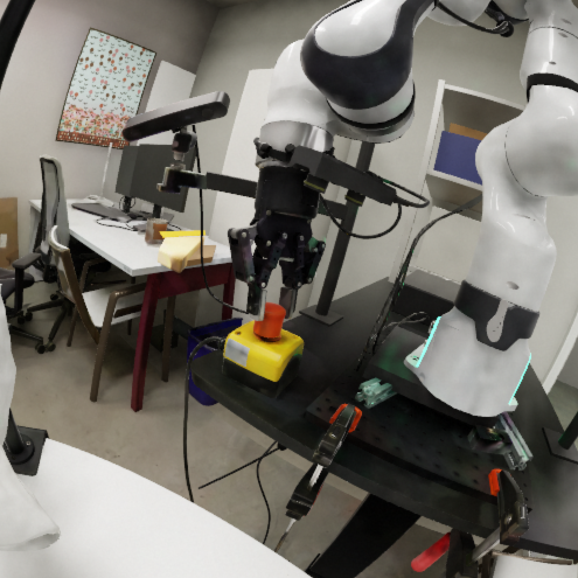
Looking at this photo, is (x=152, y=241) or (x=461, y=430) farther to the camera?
(x=152, y=241)

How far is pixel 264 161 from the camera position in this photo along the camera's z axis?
309mm

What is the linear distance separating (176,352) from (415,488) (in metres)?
1.77

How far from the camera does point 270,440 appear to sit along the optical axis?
4.294ft

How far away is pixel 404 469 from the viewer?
26.5 centimetres

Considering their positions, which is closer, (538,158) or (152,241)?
(538,158)

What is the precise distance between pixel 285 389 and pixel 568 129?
434 mm

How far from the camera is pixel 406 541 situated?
0.85 m

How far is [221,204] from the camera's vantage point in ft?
5.43

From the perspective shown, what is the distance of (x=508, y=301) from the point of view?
0.910 ft

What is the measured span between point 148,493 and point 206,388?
169 mm

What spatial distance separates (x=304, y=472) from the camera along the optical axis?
116.3 centimetres

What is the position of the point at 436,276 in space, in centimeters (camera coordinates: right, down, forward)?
(61.2, -5.2, 115.3)

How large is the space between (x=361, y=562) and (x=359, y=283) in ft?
6.00

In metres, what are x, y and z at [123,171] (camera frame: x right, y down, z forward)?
(-1.156, -0.815, 1.769)

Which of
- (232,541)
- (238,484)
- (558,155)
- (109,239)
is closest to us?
(558,155)

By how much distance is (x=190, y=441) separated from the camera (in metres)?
1.17
